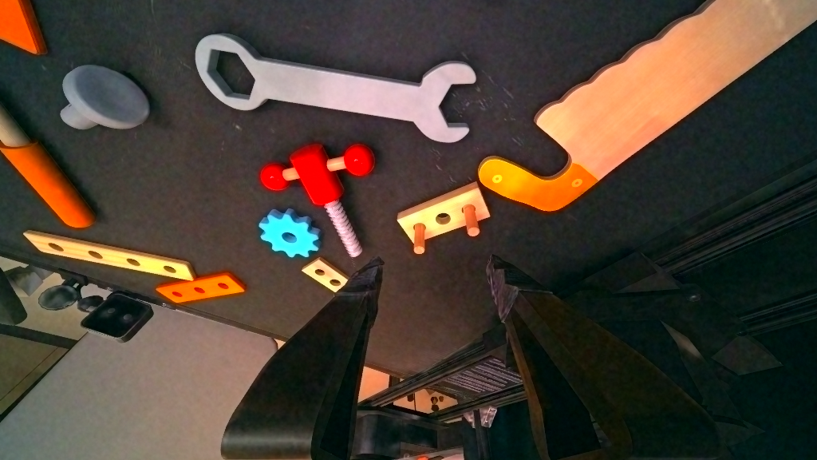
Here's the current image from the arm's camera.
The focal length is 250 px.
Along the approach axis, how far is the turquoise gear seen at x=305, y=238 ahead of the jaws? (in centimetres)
8.1 cm.
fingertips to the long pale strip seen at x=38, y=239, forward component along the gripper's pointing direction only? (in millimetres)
98 mm.
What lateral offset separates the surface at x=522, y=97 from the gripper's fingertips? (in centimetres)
Right 5.6 cm.
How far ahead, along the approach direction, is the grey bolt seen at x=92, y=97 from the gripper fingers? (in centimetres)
7.2 cm.
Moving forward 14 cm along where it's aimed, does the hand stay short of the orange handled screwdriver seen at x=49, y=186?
No.
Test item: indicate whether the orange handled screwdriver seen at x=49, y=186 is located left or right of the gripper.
Left.
